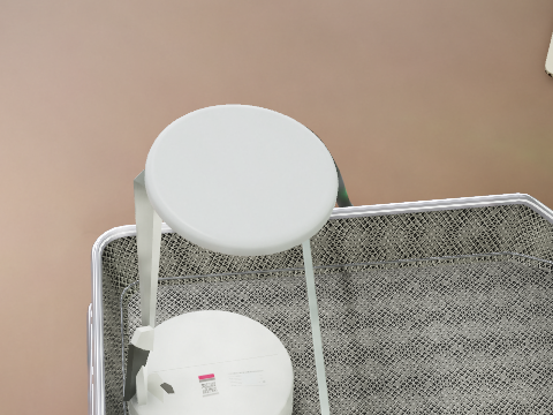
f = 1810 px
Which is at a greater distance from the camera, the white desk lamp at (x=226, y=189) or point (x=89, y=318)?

Point (x=89, y=318)

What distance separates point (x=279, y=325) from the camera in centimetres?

Around 129 cm

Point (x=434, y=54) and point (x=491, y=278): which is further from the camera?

Point (x=434, y=54)

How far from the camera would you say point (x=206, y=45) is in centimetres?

Around 169 cm

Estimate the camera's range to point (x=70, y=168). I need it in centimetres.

Around 158 cm

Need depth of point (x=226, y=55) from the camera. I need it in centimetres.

Around 168 cm

